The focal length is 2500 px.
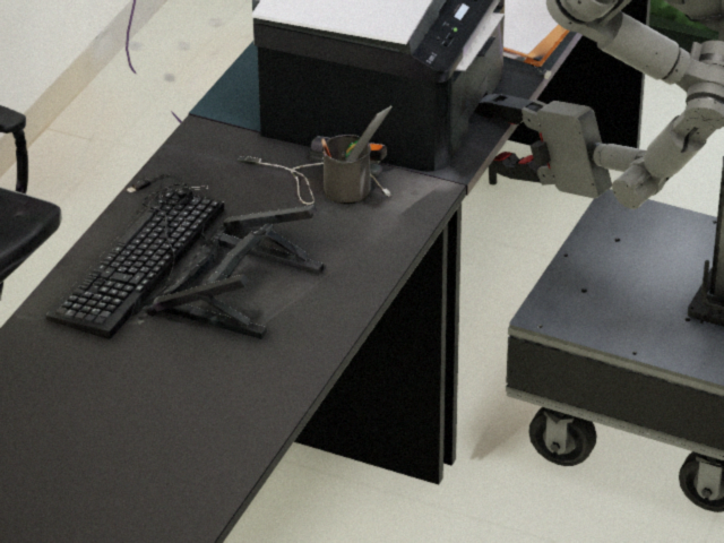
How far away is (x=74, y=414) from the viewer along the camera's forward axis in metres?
4.199

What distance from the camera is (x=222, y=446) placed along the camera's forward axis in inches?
162.72

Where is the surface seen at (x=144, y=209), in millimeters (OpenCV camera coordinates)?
(-404, -115, 4637)

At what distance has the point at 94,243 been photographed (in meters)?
4.575

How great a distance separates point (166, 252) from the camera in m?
4.520

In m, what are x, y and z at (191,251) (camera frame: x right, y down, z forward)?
(-0.311, -0.036, 4.554)

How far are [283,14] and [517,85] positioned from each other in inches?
23.59

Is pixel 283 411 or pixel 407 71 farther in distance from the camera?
pixel 407 71

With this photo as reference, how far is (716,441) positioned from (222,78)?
1.216m

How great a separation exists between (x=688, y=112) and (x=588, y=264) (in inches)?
31.46

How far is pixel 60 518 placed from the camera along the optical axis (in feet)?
13.118

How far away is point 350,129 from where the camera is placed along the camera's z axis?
4.753 meters

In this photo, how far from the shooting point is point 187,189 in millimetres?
4658

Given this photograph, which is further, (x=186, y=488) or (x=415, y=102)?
(x=415, y=102)

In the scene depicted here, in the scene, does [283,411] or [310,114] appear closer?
[283,411]

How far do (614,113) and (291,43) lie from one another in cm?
145.9

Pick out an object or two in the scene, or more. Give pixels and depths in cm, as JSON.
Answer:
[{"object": "black keyboard", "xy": [127, 265], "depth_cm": 448.9}, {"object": "pen cup", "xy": [338, 184], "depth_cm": 464.0}, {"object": "black laptop stand", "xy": [230, 322], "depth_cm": 436.7}, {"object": "long ruler", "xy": [355, 149], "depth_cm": 457.4}, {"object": "orange brown folder", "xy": [546, 49], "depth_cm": 505.4}]

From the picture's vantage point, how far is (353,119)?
4735 millimetres
